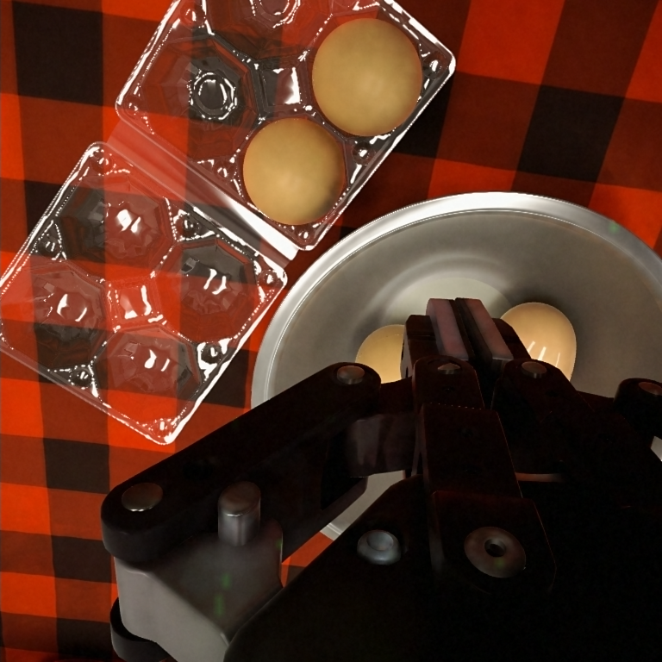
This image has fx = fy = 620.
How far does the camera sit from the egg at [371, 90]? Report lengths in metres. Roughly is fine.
0.23 m
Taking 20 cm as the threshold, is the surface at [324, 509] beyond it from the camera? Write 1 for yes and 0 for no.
0
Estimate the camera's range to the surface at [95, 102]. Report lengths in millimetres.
293 mm
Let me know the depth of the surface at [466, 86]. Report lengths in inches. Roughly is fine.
11 in
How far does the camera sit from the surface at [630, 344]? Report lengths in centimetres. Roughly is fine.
29 cm
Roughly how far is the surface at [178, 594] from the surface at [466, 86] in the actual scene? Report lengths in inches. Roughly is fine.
11 in
